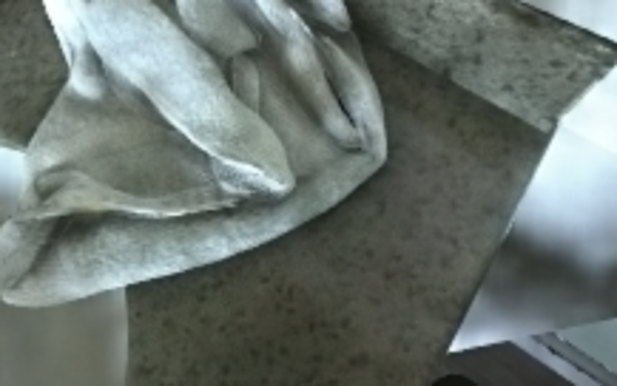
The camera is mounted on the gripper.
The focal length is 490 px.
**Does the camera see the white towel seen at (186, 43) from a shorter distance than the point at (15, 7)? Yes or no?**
Yes

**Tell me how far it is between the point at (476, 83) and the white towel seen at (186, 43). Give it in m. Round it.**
About 0.22m

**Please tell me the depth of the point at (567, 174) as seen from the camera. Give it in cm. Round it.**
About 42cm

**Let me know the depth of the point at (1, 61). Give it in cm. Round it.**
About 35cm

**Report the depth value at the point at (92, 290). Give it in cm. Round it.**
About 29cm

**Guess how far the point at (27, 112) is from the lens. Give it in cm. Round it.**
About 34cm

